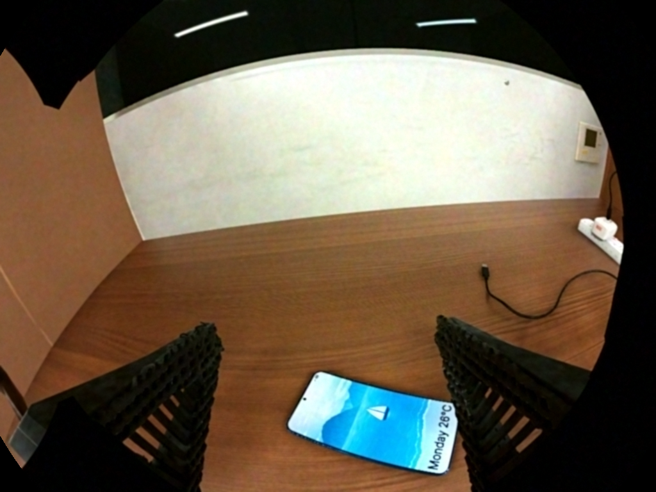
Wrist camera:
Along the camera's viewing axis, the black charger cable located at <495, 298> is 308 millimetres out.
Of the two, the white charger adapter located at <598, 226> and the blue screen phone located at <346, 430>, the one nearest the camera is the blue screen phone.
Relative to pixel <602, 321>, pixel <296, 180> is further back by 348 millimetres.
